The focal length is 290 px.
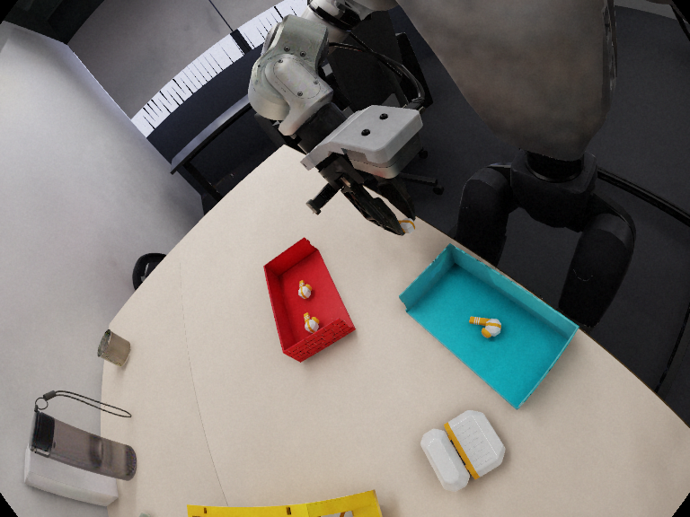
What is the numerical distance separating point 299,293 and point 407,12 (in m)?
0.343

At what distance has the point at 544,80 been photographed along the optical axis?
0.561 ft

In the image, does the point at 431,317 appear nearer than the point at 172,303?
Yes

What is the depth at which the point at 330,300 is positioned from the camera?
33.9cm

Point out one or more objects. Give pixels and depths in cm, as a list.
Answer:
- grey water bottle (94, 447): 25.9 cm
- turquoise tray (524, 321): 21.7 cm
- red tray (287, 325): 33.3 cm
- open white earbud case (482, 437): 16.5 cm

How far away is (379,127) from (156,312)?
0.623 meters

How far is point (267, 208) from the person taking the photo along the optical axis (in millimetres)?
557

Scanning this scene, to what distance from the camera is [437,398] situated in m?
0.219

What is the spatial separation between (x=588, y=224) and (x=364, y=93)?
0.898 meters

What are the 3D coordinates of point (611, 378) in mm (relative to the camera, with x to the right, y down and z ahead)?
(218, 98, 148)

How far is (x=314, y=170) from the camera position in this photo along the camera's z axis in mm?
561

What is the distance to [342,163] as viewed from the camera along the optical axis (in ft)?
0.728

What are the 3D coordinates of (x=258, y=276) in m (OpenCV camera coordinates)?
(-0.136, 0.029, 0.437)

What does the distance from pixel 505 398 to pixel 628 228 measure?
317 millimetres

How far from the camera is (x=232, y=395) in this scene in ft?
1.054

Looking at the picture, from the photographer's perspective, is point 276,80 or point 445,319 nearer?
point 276,80

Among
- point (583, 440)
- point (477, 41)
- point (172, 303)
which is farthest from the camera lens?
point (172, 303)

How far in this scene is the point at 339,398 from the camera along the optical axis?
0.856 feet
